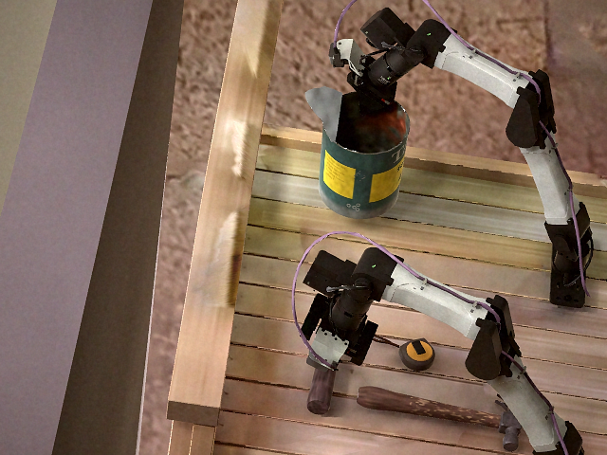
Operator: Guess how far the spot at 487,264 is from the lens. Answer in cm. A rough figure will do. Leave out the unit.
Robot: 452
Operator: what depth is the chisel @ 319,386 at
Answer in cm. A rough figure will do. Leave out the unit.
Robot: 420
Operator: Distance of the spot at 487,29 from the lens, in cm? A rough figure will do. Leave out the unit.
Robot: 601
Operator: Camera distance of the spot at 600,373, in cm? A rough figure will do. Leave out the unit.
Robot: 437
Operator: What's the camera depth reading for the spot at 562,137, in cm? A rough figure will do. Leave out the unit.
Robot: 577
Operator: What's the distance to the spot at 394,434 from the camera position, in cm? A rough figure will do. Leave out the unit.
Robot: 420
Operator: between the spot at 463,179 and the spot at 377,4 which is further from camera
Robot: spot at 377,4
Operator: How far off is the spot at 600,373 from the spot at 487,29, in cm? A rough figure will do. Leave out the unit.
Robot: 184
